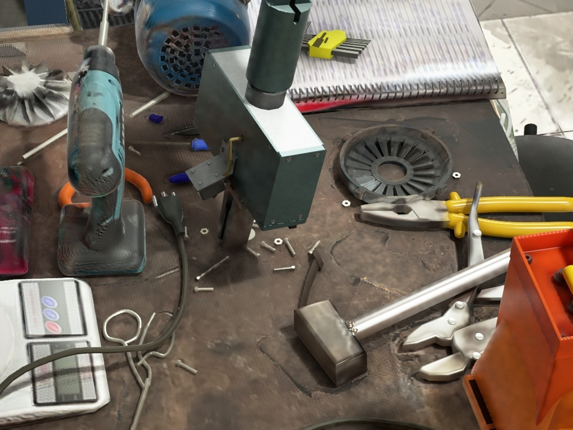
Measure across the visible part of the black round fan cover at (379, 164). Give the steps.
True span ≈ 11.2 cm
Edges: (337, 164), (452, 164)
Span in the image = 452 - 337 = 115 px
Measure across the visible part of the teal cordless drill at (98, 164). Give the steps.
True span ≈ 20.5 cm
Edges: (95, 44), (102, 274)
Span in the image = sqrt((102 - 95)^2 + (274 - 44)^2) = 230 px
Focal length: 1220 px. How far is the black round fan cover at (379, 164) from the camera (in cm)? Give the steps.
Distance = focal length * true span / span in the image = 1220 * 11.2 / 115 = 118.8 cm
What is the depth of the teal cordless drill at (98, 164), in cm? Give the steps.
Distance = focal length * true span / span in the image = 1220 * 20.5 / 230 = 108.7 cm
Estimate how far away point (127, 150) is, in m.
1.23
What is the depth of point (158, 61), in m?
1.24
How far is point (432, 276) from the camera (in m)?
1.12
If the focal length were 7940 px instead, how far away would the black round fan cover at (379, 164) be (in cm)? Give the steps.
Distance = focal length * true span / span in the image = 7940 * 11.2 / 115 = 773.3 cm
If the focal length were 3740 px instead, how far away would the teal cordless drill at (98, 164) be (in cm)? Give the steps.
Distance = focal length * true span / span in the image = 3740 * 20.5 / 230 = 333.3 cm
